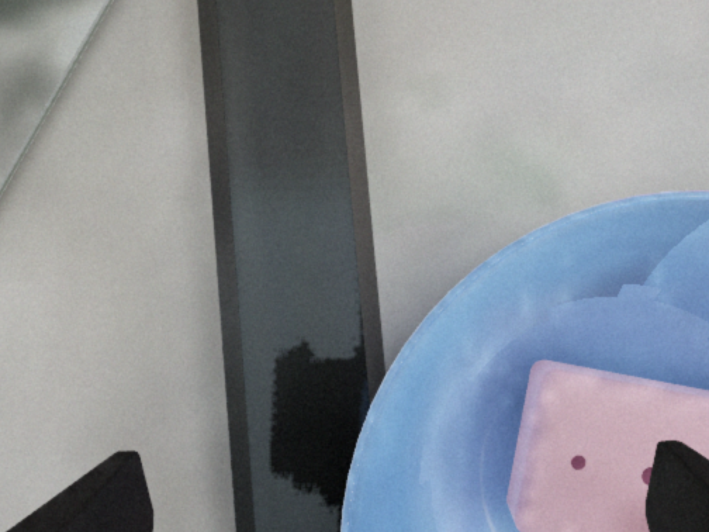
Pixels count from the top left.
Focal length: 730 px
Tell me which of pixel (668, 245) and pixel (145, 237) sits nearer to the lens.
pixel (668, 245)
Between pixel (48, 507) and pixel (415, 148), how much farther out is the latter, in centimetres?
13.6cm
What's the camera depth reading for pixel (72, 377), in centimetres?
22.3cm
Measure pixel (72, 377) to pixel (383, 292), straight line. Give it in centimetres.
9.7cm
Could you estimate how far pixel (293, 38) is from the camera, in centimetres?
22.5cm
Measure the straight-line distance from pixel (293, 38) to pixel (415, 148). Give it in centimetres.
5.1cm
